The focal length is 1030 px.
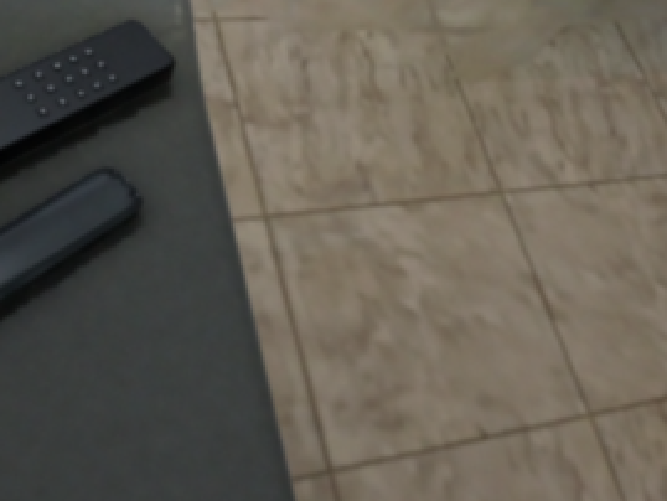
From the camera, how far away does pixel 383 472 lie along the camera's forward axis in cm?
125.4

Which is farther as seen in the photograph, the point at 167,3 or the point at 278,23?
the point at 278,23

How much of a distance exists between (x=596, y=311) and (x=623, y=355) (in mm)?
73

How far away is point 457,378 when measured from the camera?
4.395 ft

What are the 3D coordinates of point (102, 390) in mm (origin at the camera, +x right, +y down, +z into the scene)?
(-130, 79, 618)

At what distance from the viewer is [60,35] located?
73.3 centimetres

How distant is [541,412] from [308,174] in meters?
0.452

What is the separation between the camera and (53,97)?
67.8 centimetres

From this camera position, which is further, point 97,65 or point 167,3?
point 167,3

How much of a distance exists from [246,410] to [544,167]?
1024 millimetres

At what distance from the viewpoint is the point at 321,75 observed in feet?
5.073

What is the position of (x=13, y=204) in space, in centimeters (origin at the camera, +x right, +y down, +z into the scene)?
(-19.7, -3.0, 66.1)

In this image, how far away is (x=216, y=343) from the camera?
2.125ft

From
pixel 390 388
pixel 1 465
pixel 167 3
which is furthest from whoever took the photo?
pixel 390 388

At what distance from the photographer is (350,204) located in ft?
4.720

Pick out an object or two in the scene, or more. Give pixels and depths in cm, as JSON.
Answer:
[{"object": "remote", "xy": [95, 83], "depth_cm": 69.0}, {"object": "dark grey elongated case", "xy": [55, 226], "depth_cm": 64.2}]

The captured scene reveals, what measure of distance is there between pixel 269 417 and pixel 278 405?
637mm

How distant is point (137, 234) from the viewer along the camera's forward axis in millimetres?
671
